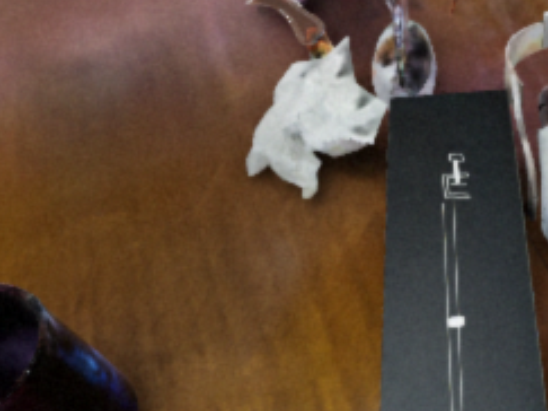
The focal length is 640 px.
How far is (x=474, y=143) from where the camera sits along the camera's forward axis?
41.0 centimetres

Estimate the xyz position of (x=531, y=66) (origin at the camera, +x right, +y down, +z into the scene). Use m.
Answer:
(0.220, -0.125, 0.540)

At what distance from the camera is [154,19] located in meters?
0.695

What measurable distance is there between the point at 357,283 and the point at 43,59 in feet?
1.248

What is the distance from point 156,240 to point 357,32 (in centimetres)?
26.2

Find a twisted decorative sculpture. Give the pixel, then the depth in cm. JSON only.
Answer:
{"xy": [402, 66], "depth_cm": 50.7}

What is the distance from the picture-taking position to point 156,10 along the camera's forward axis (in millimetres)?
704

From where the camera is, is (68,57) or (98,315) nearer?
(98,315)

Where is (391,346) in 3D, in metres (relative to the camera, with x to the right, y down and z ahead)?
(0.060, 0.074, 0.335)

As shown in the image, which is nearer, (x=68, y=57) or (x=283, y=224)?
(x=283, y=224)

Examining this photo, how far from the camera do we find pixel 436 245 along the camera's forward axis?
0.367m

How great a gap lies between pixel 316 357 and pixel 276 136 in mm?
183

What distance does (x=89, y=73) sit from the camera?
661mm

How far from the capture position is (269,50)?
630mm

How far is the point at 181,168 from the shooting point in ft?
1.833

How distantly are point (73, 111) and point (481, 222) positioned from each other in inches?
15.13

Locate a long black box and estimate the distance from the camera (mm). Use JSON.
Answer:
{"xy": [452, 265], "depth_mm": 354}

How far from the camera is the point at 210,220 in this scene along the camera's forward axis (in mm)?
517
